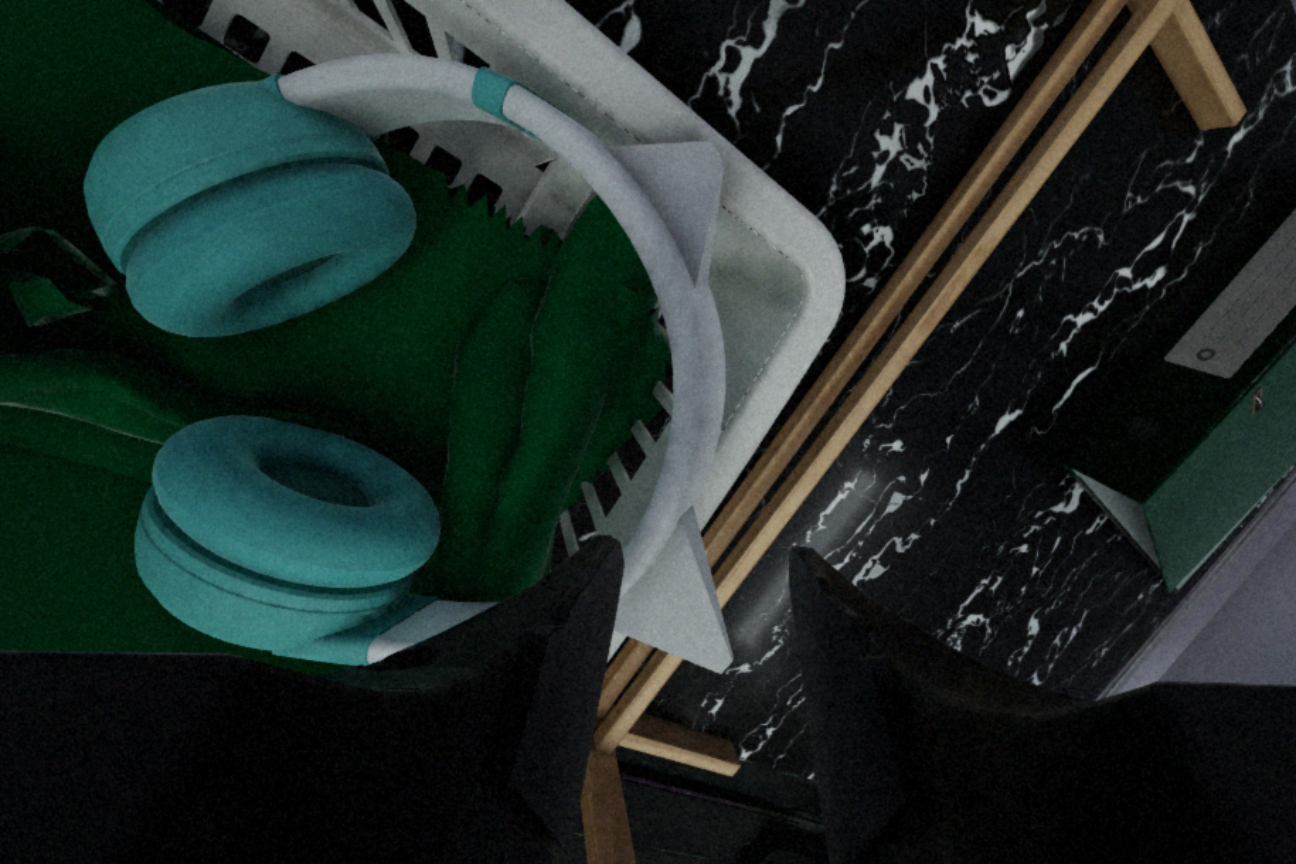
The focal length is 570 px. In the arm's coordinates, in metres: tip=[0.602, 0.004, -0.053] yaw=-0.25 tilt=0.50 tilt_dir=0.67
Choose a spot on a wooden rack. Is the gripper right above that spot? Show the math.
Wooden rack: pixel (1172, 24)
Where the gripper would land: (683, 490)
Error right in the image ≈ 0.358 m
Error up in the image ≈ 0.181 m
Image right, in the arm's axes = (cos(yaw), sin(yaw)) = (cos(-0.25), sin(-0.25)) = (0.969, -0.247)
Image up, in the arm's axes = (-sin(yaw), cos(yaw)) = (0.247, 0.969)
Move = error right × image right + error up × image up = 0.358 × (0.969, -0.247) + 0.181 × (0.247, 0.969) = (0.392, 0.087) m
New position = tip + move = (0.602, 0.004) + (0.392, 0.087) = (0.994, 0.091) m
Distance to move = √(0.392² + 0.087²) = 0.402 m
Lined up (within 0.02 m)? 0.402 ≥ 0.02, so no
